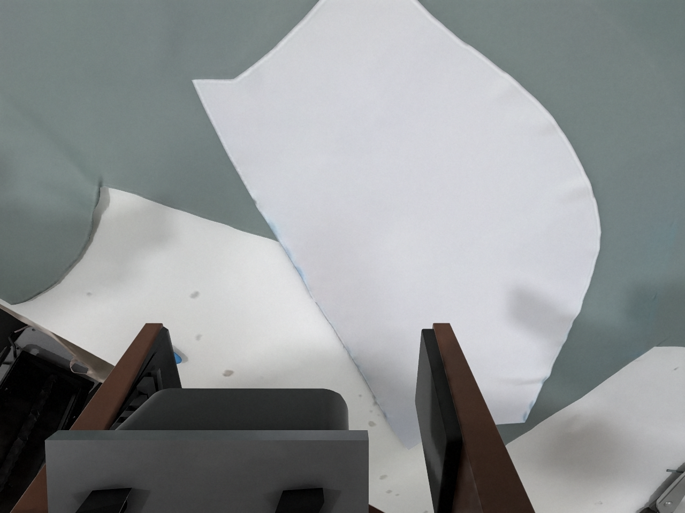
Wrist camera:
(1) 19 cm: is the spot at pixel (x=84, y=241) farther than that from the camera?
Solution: yes
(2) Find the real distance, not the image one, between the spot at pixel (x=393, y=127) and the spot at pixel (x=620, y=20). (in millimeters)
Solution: 125 mm
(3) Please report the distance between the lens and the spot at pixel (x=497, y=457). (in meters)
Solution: 0.091 m
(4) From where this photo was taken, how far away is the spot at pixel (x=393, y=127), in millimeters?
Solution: 274 mm
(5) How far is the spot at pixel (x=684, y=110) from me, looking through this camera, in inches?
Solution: 11.3 in
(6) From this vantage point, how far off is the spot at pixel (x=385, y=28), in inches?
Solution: 9.7 in
